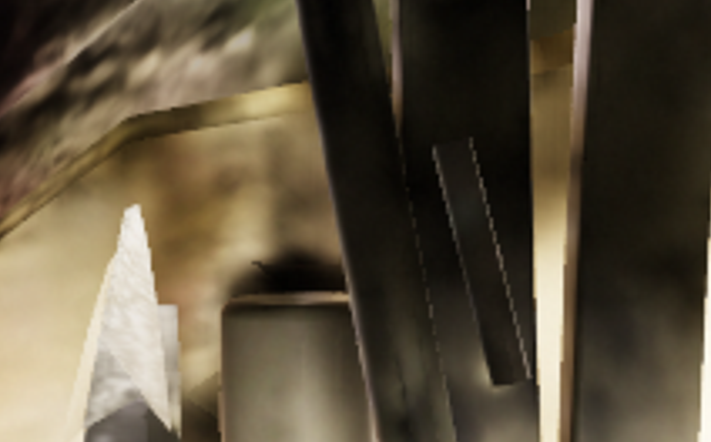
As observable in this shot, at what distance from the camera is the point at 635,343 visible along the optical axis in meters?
0.168

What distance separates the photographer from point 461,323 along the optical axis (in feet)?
0.561

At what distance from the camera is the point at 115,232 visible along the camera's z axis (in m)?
0.200

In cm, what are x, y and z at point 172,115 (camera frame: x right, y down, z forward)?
(-1.9, -1.1, 19.6)

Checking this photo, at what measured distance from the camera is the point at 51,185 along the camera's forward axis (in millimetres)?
200

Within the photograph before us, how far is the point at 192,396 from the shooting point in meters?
0.218

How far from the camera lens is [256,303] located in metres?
0.197

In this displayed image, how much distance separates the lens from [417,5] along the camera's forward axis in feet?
0.546

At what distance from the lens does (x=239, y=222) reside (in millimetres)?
201

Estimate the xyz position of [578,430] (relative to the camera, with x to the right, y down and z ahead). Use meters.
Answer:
(0.020, 0.019, 0.170)

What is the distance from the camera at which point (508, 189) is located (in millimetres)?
170
